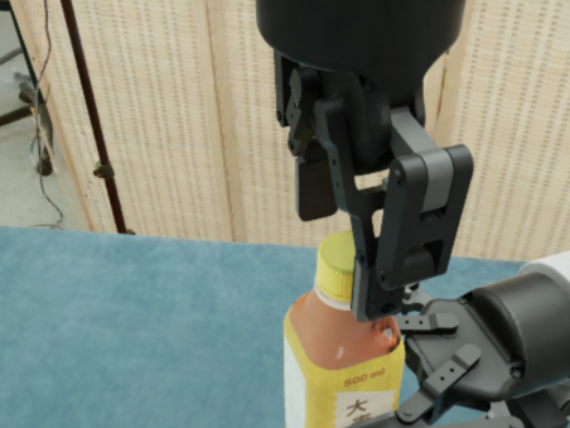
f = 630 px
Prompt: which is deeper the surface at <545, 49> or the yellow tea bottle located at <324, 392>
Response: The surface at <545, 49>.

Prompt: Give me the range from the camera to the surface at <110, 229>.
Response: The camera is 1.88 meters from the surface at <110, 229>.

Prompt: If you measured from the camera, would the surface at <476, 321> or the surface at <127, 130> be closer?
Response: It looks like the surface at <476, 321> is nearer.

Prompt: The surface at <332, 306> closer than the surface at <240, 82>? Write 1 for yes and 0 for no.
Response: 1

